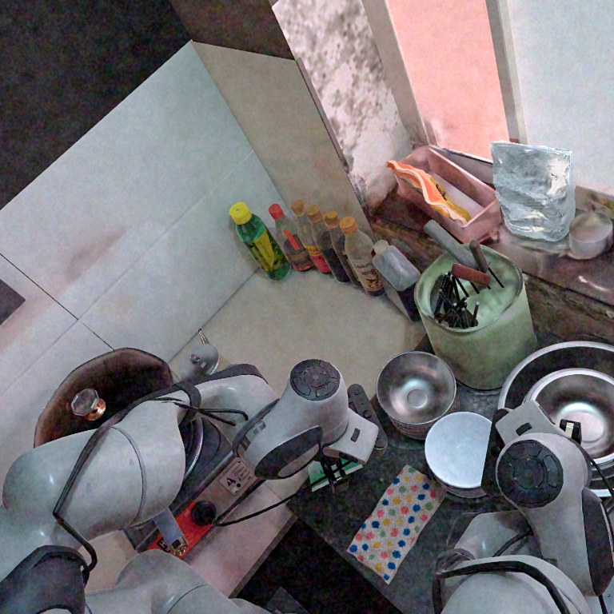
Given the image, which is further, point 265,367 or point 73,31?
point 265,367

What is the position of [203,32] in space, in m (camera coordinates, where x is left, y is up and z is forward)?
(0.212, 0.563, 1.250)

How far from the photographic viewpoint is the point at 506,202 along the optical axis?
1.143 m

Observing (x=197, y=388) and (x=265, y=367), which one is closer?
(x=197, y=388)

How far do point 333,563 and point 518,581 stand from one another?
5.337ft

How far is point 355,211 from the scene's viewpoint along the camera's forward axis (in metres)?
1.410

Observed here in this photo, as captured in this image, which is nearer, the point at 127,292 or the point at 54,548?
the point at 54,548

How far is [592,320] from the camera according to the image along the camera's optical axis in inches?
43.36

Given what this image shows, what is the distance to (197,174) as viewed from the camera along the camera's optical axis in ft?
4.777

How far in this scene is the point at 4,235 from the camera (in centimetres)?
121.7

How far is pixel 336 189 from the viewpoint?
1.390 meters

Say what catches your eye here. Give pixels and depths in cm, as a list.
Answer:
- red utensil handle [484, 277]: 109.5 cm
- crumpled pale-blue bag [548, 211]: 109.6 cm
- polka dot cloth [396, 507]: 116.6 cm
- greyish-white tub [596, 225]: 109.5 cm

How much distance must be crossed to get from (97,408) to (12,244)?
1.226 ft

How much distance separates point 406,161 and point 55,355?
2.989ft

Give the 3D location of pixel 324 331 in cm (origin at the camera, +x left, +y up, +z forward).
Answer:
(-4.2, -6.0, 149.4)

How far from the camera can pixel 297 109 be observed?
1.225 meters

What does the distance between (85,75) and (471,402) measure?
1005 mm

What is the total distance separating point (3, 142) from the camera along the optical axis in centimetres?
114.7
